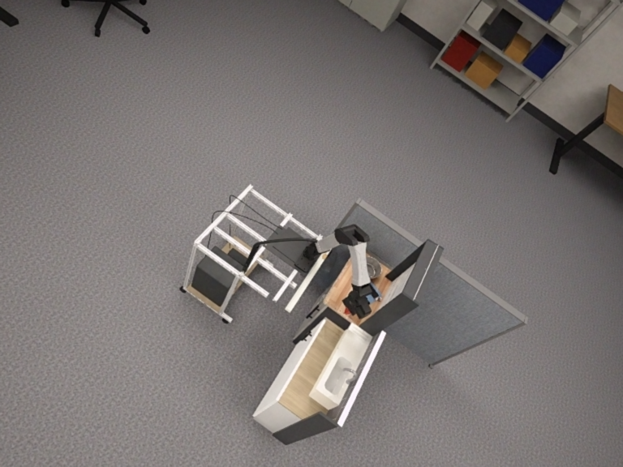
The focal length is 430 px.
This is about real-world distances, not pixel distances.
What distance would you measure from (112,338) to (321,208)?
1606 mm

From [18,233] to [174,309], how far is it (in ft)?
3.046

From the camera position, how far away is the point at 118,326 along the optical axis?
2246mm

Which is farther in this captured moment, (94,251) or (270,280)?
(270,280)

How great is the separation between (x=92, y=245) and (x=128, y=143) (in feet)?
2.579

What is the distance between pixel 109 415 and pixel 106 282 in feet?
2.265

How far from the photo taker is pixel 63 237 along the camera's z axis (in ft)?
7.816

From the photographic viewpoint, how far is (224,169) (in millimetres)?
3003

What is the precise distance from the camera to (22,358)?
2028 millimetres

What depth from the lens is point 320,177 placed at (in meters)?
3.279

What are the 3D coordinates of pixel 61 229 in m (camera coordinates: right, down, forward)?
(-1.406, -0.025, 2.401)

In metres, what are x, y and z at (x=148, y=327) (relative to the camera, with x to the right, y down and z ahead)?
(-0.878, 0.503, 2.294)

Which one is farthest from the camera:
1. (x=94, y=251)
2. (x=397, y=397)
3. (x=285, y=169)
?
(x=285, y=169)

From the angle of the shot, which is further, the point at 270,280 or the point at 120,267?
the point at 270,280

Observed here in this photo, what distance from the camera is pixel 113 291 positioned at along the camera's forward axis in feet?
7.635

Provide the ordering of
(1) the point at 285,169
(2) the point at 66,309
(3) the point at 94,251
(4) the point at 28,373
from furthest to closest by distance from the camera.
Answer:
(1) the point at 285,169, (3) the point at 94,251, (2) the point at 66,309, (4) the point at 28,373

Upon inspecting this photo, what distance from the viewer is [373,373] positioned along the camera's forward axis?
260.6 centimetres

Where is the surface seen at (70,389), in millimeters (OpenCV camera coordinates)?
(-1144, 743, 2032)

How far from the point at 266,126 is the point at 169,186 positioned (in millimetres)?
971

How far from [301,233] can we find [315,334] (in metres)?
1.008

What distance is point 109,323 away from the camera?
2239mm

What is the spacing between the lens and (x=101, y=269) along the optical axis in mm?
2364
